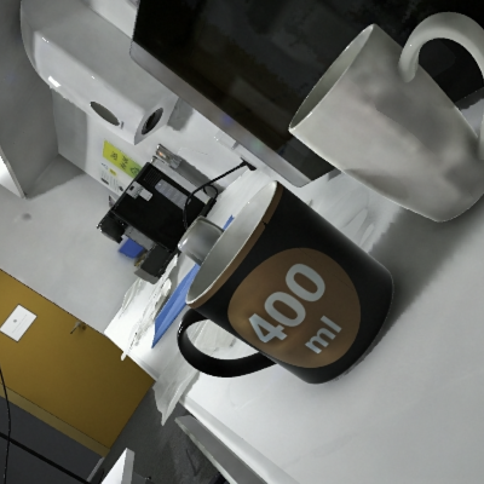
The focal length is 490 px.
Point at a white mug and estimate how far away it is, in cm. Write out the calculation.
Pixel: (378, 84)
Endpoints: (367, 187), (476, 23)
Apparent size = √((476 − 367)² + (187 − 23)²) = 197 px
Real size ≈ 9.2 cm
Distance = focal length × real size ÷ apparent size = 490 × 9.2 ÷ 197 = 22.9 cm
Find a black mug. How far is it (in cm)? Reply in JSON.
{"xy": [261, 278], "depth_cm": 24.9}
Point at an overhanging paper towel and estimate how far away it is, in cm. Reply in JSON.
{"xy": [180, 372], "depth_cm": 57.2}
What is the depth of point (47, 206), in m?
2.28
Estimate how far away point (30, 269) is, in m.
2.22
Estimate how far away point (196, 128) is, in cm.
130.2
